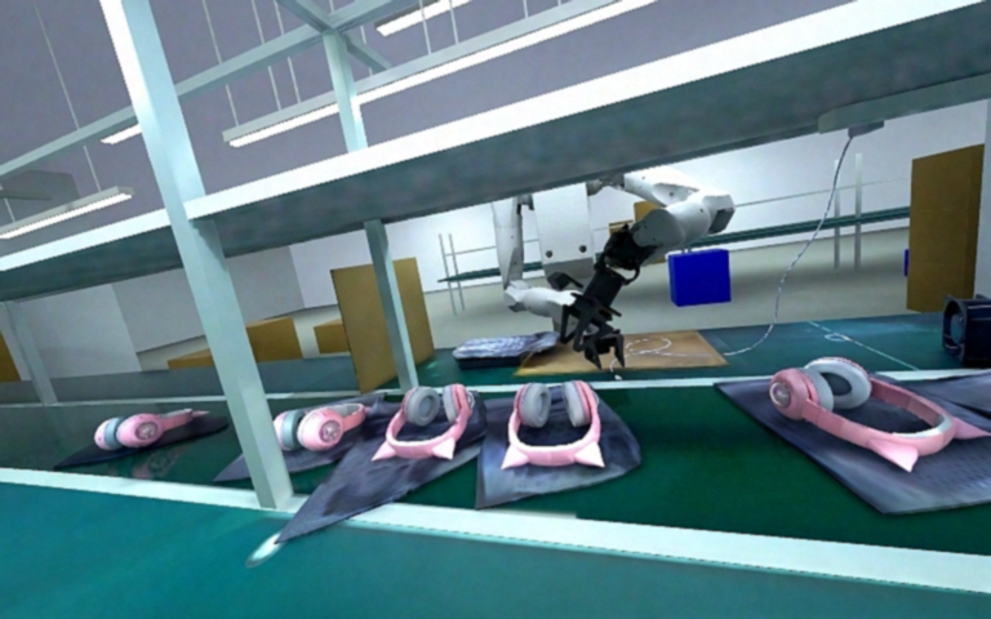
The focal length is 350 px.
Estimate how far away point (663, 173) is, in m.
1.057
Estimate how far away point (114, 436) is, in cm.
94.6
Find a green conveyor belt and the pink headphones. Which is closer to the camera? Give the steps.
Green conveyor belt: at (734, 489), depth ≈ 48.7 cm
Pink headphones: at (293, 433), depth ≈ 77.5 cm
Comparison: 48.7 < 77.5
Closer: green conveyor belt
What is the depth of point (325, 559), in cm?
48.5
